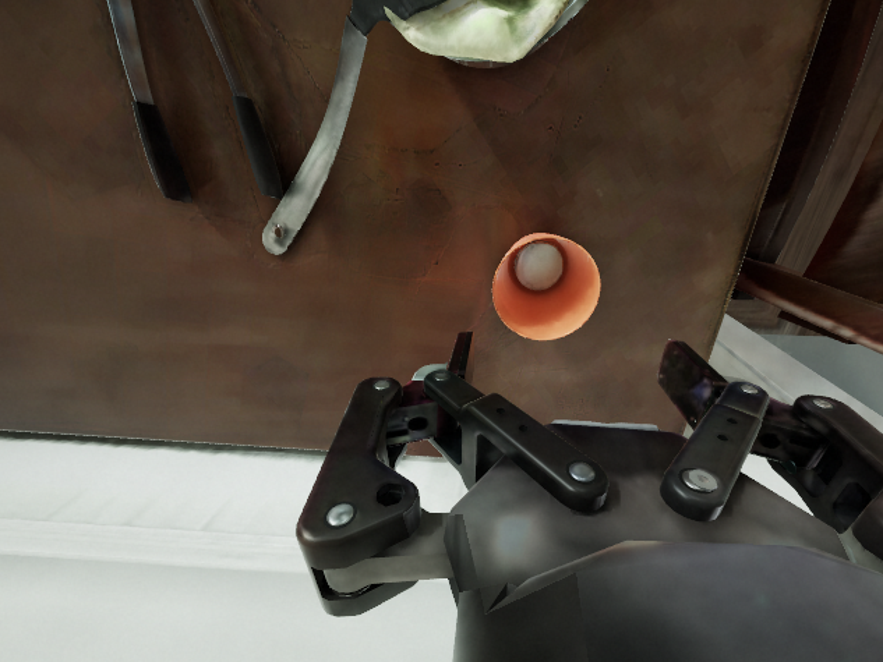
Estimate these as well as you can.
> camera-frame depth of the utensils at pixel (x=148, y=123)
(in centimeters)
It's roughly 27.5 cm from the lens.
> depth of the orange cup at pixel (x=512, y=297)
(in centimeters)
It's roughly 30.6 cm from the lens.
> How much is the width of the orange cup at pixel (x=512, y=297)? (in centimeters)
The orange cup at pixel (x=512, y=297): about 8.3 cm.
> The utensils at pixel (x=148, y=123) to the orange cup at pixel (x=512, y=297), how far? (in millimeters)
It comes to 318 mm.
